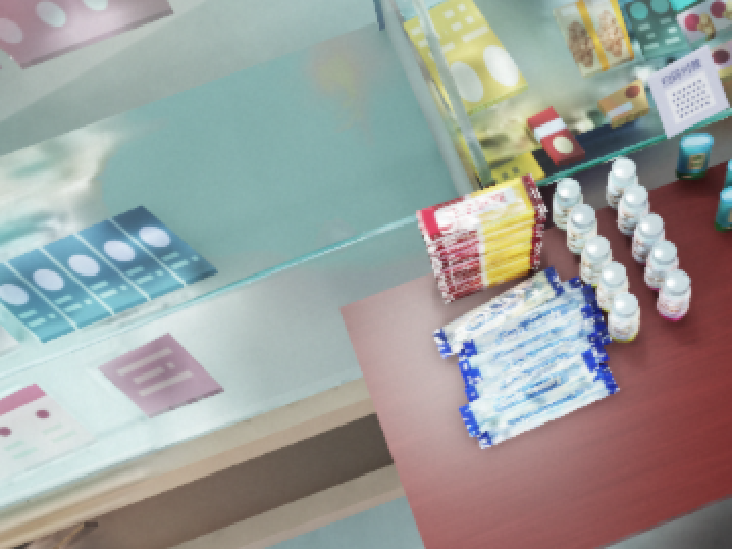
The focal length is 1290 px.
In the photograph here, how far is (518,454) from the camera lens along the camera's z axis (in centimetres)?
152.2

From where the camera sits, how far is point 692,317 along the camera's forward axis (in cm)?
156.9

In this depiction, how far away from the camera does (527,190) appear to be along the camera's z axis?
5.038 feet

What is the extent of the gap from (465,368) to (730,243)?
1.215ft

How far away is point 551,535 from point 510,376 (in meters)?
0.195

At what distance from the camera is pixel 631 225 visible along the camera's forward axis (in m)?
1.594

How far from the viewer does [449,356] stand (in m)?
1.588

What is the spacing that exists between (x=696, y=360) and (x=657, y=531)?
745 millimetres

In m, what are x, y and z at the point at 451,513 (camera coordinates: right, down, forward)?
(0.100, 0.279, 1.501)

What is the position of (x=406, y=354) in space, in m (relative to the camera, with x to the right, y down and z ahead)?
(0.051, 0.099, 1.597)

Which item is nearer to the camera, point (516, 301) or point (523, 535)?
point (523, 535)

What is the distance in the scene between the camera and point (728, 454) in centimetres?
148.8

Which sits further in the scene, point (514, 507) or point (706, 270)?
point (706, 270)

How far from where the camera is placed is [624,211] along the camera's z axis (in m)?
1.576

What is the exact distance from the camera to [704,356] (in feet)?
5.068

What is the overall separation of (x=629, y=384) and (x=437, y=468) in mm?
251

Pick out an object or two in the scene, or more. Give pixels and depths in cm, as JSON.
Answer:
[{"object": "blue white snack pack", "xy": [518, 423], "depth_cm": 153.2}]
